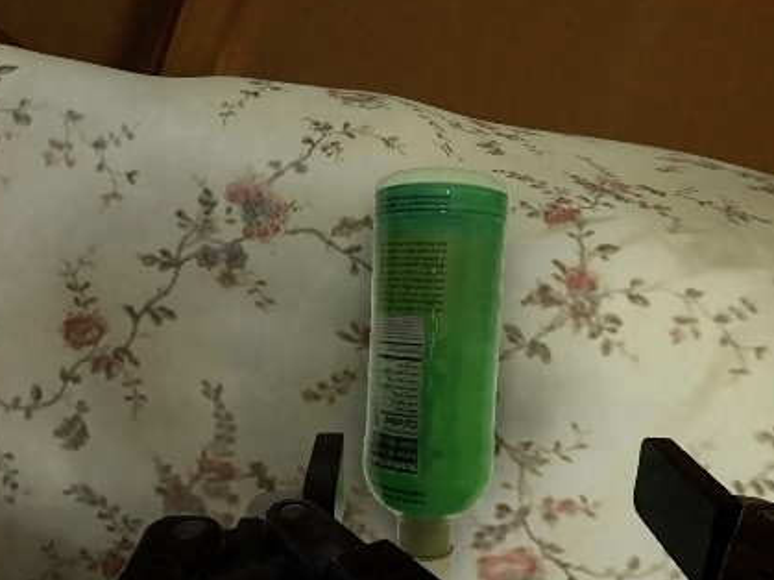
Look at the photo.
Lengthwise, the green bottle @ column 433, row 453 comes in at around 188 millimeters.
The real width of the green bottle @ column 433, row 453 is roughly 62 millimeters.
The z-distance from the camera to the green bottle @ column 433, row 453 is 276 millimeters.
